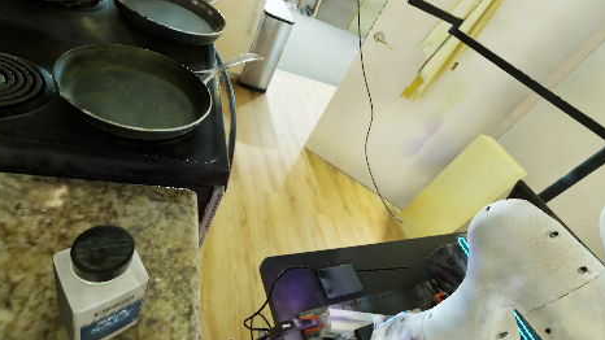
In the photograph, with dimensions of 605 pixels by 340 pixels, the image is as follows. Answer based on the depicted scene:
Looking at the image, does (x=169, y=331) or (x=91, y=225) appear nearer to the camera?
(x=169, y=331)

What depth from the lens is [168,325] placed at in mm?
436

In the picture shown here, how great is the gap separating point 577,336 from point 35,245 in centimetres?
67.7

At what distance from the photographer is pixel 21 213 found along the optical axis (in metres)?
0.451

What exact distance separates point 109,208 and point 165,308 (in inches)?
7.62

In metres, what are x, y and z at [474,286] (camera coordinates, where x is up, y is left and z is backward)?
(-0.159, -0.234, -0.432)

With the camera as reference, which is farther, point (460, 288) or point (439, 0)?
point (439, 0)

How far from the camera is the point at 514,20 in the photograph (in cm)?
164.4

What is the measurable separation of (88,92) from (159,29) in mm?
316

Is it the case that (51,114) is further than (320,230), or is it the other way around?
(320,230)

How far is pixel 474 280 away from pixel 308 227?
1.540m

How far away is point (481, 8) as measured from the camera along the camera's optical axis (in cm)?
164.7

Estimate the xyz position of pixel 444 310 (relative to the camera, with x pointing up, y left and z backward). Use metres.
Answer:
(-0.215, -0.216, -0.482)

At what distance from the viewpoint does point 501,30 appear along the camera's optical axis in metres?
1.685

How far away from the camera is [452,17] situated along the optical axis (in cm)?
99.7

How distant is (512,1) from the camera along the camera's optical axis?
161.0 centimetres

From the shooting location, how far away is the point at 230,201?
1822 millimetres
